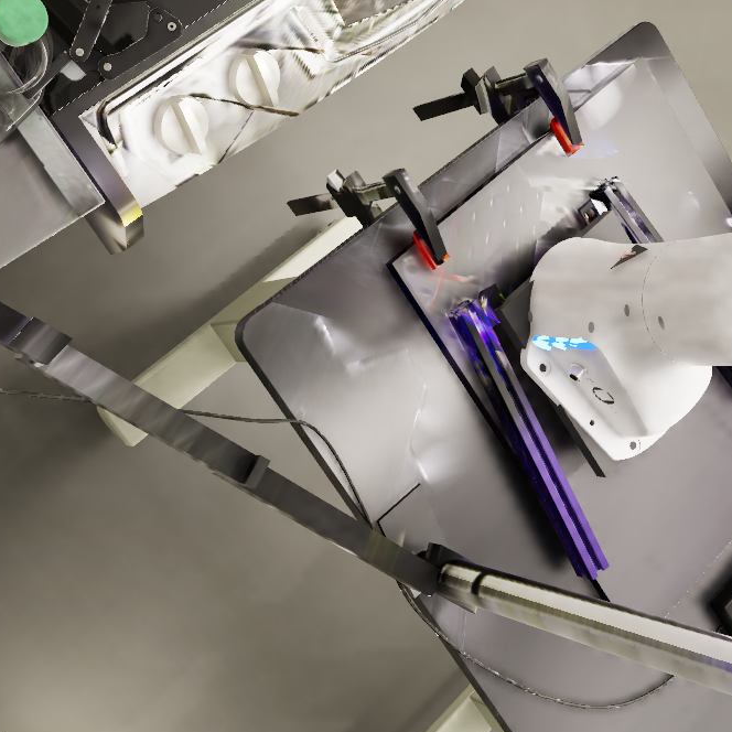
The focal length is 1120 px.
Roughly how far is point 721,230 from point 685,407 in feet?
0.884

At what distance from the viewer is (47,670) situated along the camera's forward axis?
5.821 feet

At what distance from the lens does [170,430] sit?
33.58 inches

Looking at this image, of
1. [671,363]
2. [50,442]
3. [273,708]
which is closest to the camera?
[671,363]

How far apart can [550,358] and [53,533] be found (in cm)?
100.9

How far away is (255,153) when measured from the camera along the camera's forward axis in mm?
1945

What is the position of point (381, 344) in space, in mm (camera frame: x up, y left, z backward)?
(21, -15, -1057)

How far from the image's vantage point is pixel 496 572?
0.965 m

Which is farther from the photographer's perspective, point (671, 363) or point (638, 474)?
point (638, 474)

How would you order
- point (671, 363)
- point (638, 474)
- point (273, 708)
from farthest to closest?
point (273, 708), point (638, 474), point (671, 363)

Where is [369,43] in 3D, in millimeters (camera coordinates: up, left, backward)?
(307, -4, -1050)

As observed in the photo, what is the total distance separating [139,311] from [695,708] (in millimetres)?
1049

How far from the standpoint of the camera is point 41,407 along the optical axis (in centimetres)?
176.6

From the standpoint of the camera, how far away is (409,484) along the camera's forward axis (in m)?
1.072

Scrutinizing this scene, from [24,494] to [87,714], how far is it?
1.221 ft

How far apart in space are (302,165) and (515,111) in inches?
34.02

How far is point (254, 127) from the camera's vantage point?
3.262 feet

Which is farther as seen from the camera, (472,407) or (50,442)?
(50,442)

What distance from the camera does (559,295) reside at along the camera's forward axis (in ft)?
3.443

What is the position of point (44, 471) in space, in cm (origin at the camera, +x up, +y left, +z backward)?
(-16.9, 51.5, -177.0)

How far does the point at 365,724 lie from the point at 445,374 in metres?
1.153

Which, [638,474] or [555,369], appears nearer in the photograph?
[555,369]

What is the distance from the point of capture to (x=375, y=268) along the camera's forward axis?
1.054m
